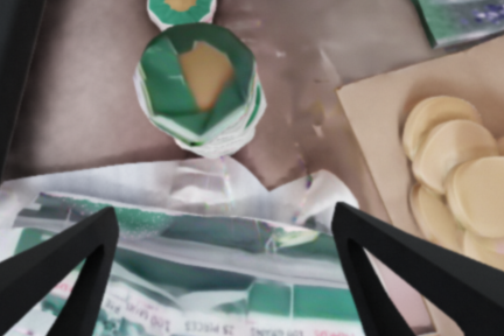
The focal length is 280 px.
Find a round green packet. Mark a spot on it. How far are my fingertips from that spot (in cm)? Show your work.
Where the fingertips would meet: pixel (226, 216), depth ≈ 11.6 cm
Round green packet: pixel (201, 74), depth ≈ 21.8 cm
Forward = object depth - fingertip depth = 21.8 - 11.6 = 10.2 cm
Right of the fingertips ≈ -2.0 cm
Down from the fingertips ≈ -8.7 cm
Distance = √(forward² + right² + down²) = √(10.2² + (-2.0)² + (-8.7)²) = 13.6 cm
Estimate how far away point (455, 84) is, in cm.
36.8
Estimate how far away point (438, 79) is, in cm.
36.9
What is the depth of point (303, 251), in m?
0.285
